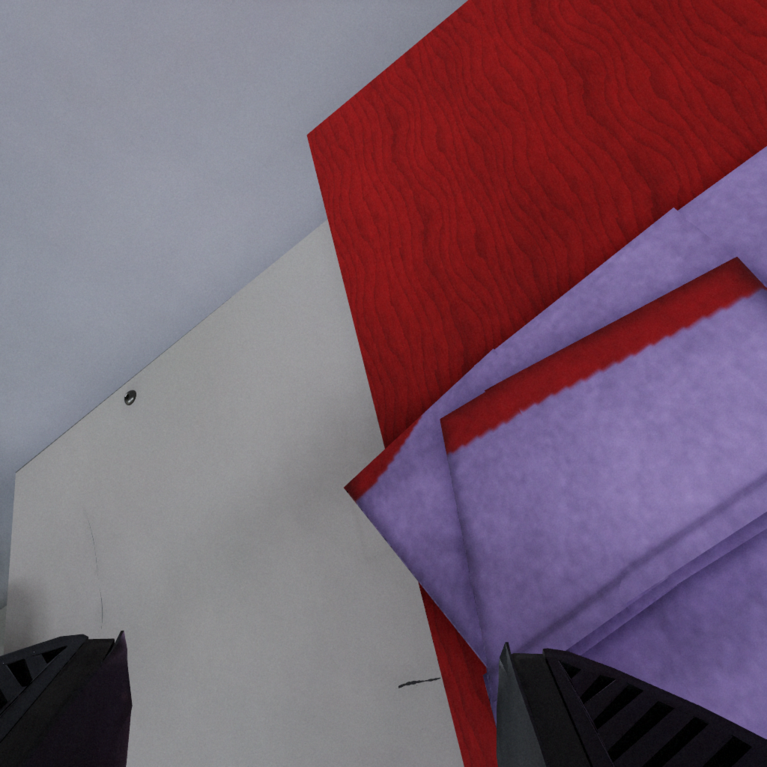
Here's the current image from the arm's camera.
Prompt: find the forward offset of pixel <643, 288> from the fingertips along the tool axis
Answer in centimetres. Number only.
Response: 11.8

Prompt: What is the projected distance from the fingertips to pixel <701, 320> along the approach direction in centimetres? Number only.
Response: 9.8

Prompt: What vertical offset, in the gripper frame, lies between pixel <701, 320> and the gripper's approach axis in centimetres?
Response: up by 5.0

Prompt: How far are the gripper fingertips from pixel <462, 532> in centimetres? Number only.
Response: 11.4

Prompt: sideways + vertical offset from gripper axis to pixel <643, 288>
Answer in centimetres.
Response: right by 8.7 and up by 5.9

